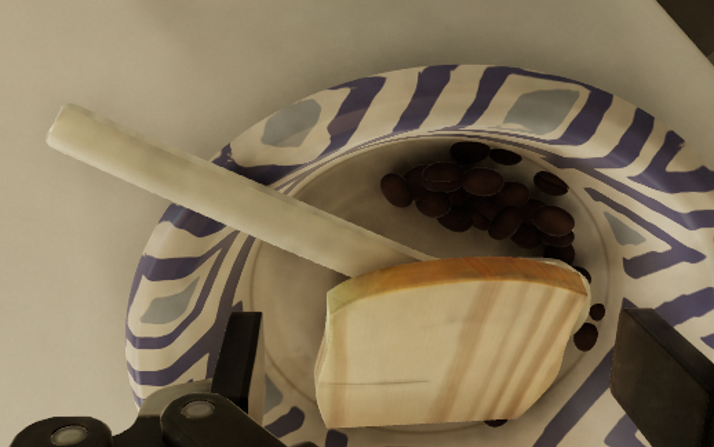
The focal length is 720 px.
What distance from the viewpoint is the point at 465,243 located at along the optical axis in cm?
19.5

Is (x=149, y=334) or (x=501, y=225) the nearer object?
(x=149, y=334)

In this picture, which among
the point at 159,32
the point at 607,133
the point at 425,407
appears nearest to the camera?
the point at 607,133

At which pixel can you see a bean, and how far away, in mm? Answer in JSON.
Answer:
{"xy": [510, 221], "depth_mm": 183}

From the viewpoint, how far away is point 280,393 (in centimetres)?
21.1

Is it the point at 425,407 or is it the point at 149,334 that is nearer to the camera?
the point at 149,334

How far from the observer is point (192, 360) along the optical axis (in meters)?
0.177

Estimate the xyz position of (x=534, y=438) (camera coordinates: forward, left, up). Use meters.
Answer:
(0.215, -0.053, -0.064)

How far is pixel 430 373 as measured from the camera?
0.611 ft

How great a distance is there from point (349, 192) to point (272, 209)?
0.045 metres

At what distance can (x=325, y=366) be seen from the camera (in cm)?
17.8

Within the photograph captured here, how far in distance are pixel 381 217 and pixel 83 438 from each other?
0.337ft

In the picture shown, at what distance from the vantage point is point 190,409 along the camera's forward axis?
11.2 centimetres

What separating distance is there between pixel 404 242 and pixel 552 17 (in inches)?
2.64

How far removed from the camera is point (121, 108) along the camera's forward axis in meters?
0.176

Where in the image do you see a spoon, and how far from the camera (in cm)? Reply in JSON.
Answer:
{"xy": [360, 257], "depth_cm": 15.8}

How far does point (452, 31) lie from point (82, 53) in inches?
3.45

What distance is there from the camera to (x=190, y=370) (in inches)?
6.98

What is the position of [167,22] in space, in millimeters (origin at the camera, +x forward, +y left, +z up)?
(167, 44, 47)
